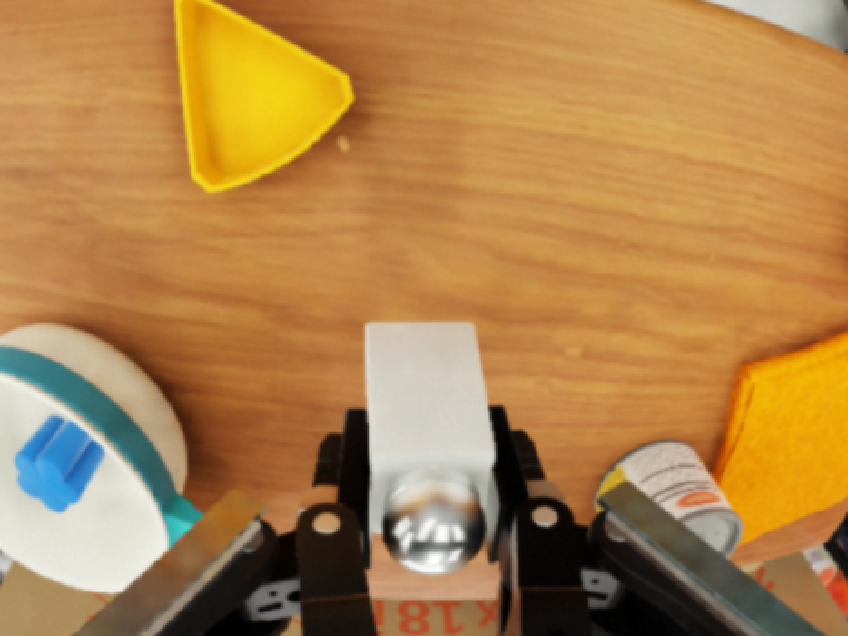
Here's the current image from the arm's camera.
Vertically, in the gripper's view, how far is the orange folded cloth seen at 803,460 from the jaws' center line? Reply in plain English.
In the tool frame, the up-or-down offset from the tool line to the orange folded cloth seen at 803,460 is 105 mm down.

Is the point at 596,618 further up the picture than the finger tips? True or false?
False.

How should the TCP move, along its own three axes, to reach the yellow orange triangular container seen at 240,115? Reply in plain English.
In the end effector's own frame, reaching the yellow orange triangular container seen at 240,115 takes a move of 64 mm left, 80 mm up and 76 mm forward.

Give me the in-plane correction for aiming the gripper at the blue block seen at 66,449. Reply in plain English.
Along its own axes, the gripper should go toward the blue block seen at 66,449 by 164 mm left and 63 mm down.

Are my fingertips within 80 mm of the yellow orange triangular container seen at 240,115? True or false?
False.

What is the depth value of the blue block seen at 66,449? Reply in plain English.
By my estimate, the blue block seen at 66,449 is 214 mm from the camera.

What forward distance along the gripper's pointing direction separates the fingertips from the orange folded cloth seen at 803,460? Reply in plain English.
Along the gripper's pointing direction, the orange folded cloth seen at 803,460 lies ahead of the fingertips by 68 mm.

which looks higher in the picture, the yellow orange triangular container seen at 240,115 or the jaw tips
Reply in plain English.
In the picture, the yellow orange triangular container seen at 240,115 appears higher than the jaw tips.

